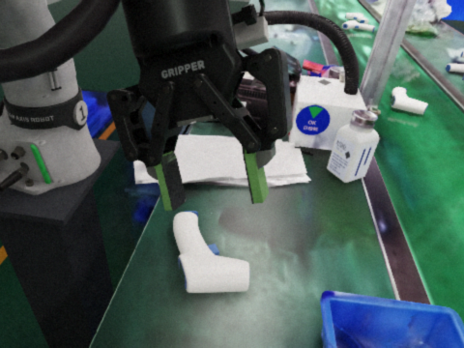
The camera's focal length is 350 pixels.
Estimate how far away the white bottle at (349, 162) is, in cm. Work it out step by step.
Actual span ≈ 9.7 cm
Edge pixels: (344, 182), (359, 132)
Span in pixels = √((359 - 344)² + (182 - 132)²) = 52 px
Distance from the camera = focal length × actual span / span in pixels = 350 × 9.7 / 52 = 65.3 cm
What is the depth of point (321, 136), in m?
0.691
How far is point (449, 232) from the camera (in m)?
0.586
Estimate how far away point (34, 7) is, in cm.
42.5
